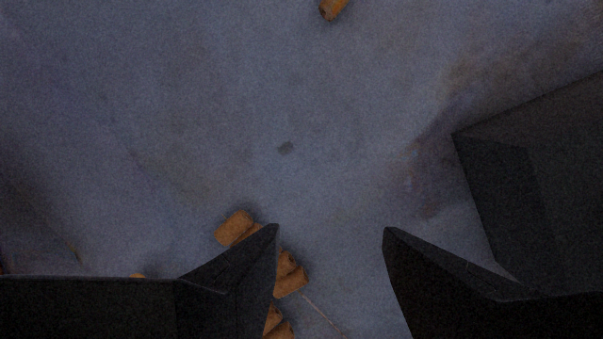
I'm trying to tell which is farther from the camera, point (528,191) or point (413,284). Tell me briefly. Point (528,191), by depth.
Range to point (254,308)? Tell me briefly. Somewhere near 0.073 m.
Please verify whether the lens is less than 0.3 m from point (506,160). yes
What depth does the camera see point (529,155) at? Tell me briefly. About 0.166 m from the camera.
